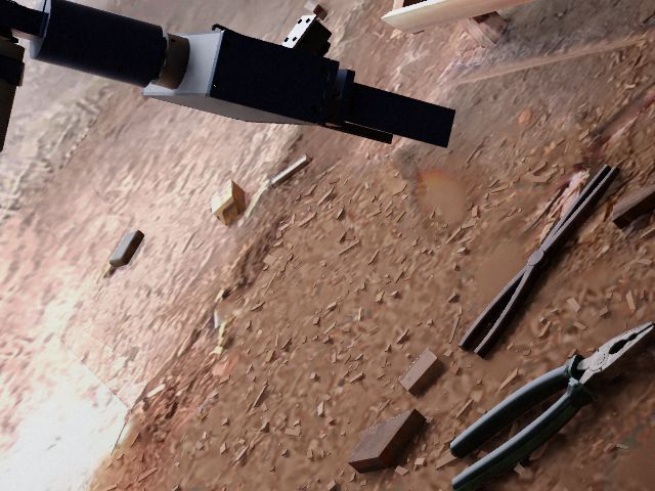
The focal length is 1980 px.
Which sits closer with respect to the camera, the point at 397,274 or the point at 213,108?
the point at 213,108

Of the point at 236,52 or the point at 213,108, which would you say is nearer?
the point at 236,52

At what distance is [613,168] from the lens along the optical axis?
4.806ft

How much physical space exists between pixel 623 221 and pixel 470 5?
29.4 cm

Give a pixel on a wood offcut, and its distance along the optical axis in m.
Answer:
(425,365), 1.471 m

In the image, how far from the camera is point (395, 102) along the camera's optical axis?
52.63 inches

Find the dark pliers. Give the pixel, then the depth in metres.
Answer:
(582, 205), 1.460 metres

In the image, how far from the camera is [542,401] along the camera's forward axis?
1.33 meters

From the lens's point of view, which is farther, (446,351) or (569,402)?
(446,351)

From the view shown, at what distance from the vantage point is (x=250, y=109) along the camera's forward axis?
130.0cm

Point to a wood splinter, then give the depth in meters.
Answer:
(278,181), 1.908 meters

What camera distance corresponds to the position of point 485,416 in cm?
135.2

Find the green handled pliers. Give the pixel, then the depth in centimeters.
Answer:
[615,362], 128.1 centimeters

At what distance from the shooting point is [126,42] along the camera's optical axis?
129.6 centimetres

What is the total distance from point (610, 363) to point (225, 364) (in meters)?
0.53

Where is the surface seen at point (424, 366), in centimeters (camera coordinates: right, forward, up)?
(7.2, 147.1, -9.0)

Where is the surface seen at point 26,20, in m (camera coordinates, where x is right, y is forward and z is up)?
(-0.194, 1.275, 0.145)

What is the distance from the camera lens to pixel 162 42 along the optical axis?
130.7cm

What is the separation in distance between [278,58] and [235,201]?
658 mm

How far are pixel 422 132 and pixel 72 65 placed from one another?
0.24m

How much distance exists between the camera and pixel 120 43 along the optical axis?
50.95 inches
